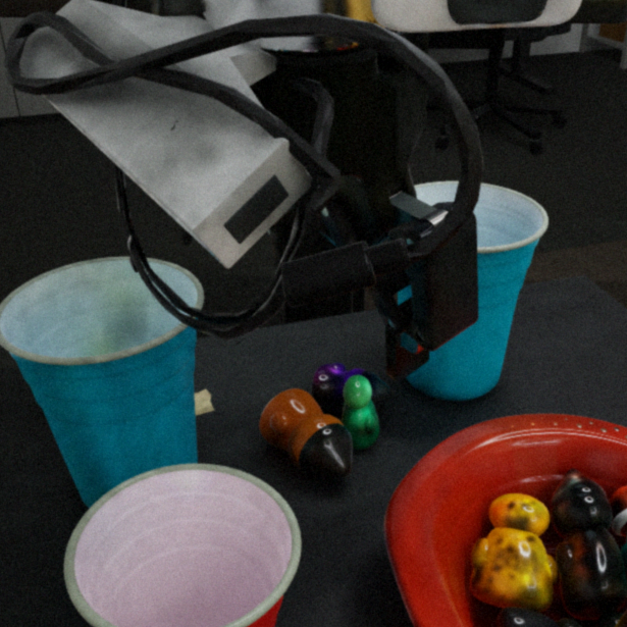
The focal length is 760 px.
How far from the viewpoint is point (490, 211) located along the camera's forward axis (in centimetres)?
47.8

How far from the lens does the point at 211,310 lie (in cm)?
199.5

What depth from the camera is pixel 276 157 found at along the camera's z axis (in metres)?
0.203

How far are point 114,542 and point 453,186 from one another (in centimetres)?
30.5

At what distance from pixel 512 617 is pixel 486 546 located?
3.4cm

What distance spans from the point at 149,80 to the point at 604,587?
0.267 metres

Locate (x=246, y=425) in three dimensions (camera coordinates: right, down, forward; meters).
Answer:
(-0.041, 0.068, 0.463)

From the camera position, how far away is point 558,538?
0.376 metres

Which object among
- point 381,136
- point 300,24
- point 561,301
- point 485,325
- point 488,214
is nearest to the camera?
point 300,24

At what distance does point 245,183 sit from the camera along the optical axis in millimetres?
201

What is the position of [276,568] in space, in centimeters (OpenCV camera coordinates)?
(-1.3, 9.4, 28.0)

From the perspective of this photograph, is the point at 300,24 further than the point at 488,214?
No

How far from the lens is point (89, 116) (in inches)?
9.42

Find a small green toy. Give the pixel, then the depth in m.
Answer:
(354,392), 0.432 m

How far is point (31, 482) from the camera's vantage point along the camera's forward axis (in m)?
0.426

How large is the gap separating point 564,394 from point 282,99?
0.995 feet

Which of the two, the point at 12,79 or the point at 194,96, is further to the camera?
the point at 12,79

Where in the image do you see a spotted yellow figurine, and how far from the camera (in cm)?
[513, 539], 33.7 cm

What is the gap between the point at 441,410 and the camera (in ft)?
1.546

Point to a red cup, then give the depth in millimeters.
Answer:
(152, 589), 303 millimeters

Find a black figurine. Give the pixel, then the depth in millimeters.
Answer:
[593, 549], 329 millimeters
